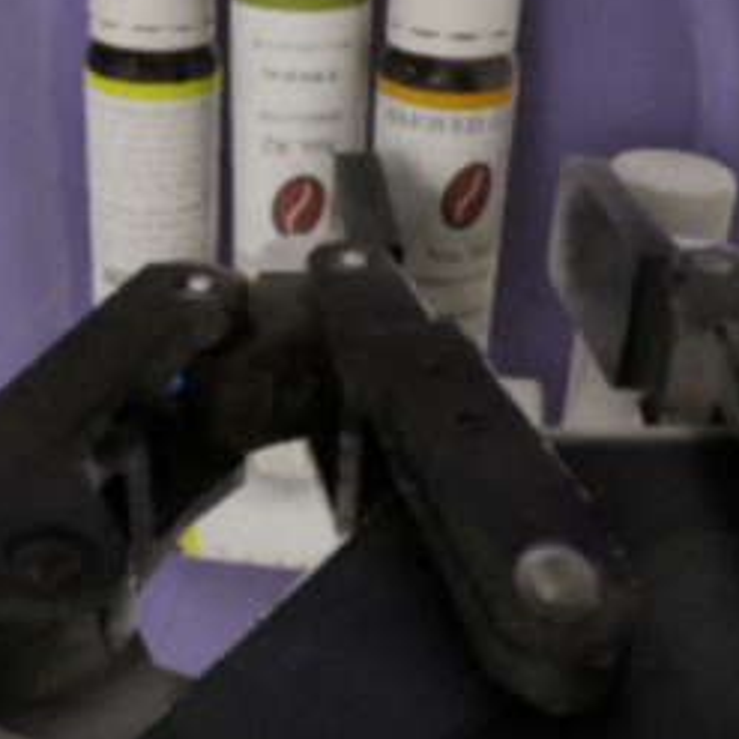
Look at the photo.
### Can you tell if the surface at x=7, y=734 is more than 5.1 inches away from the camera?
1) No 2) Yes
1) No

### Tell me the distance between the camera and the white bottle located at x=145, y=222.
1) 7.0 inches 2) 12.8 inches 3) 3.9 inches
1) 7.0 inches

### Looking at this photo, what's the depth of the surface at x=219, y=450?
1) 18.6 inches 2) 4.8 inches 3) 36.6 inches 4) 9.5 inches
2) 4.8 inches

